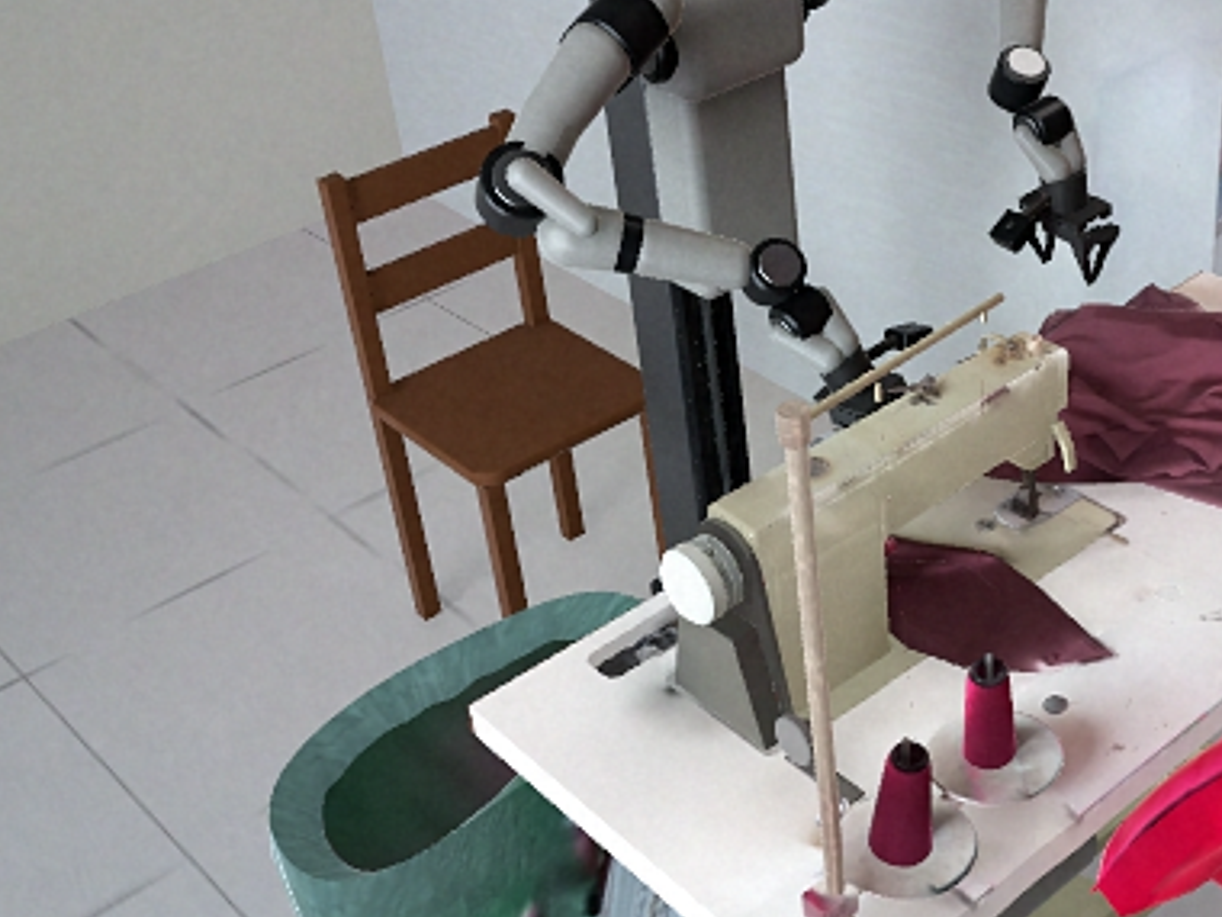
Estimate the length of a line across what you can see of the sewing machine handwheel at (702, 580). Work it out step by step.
Physical span: about 7.4 cm
Edge pixels: (684, 544), (720, 616)
Span in pixels = sqrt((720 - 684)^2 + (616 - 544)^2) = 80 px
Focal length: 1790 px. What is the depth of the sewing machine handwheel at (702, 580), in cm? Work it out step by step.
Distance from the camera = focal length * physical span / span in pixels = 1790 * 7.4 / 80 = 165.6 cm
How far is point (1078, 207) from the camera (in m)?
2.158
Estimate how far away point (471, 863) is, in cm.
194.9
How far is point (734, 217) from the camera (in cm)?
225.5
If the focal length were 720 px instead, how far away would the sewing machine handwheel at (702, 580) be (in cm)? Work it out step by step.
Distance from the camera = focal length * physical span / span in pixels = 720 * 7.4 / 80 = 66.6 cm
